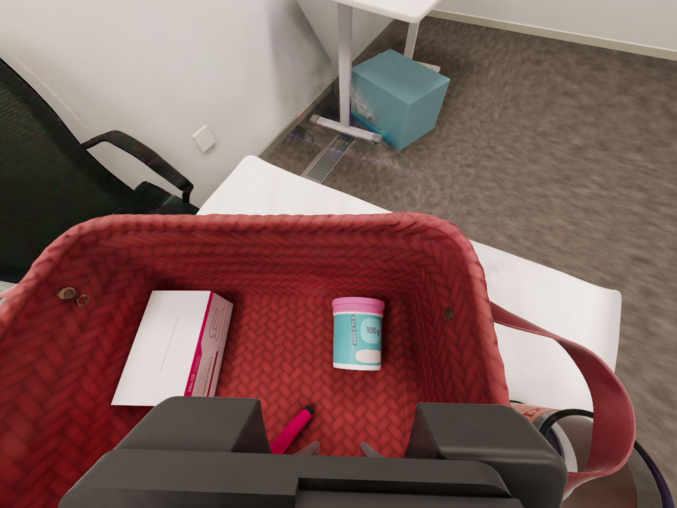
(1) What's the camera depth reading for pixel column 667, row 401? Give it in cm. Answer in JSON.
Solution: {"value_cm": 86.3}
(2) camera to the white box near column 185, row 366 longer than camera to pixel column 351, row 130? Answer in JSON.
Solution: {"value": false}
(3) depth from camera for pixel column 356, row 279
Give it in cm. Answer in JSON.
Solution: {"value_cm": 30.0}
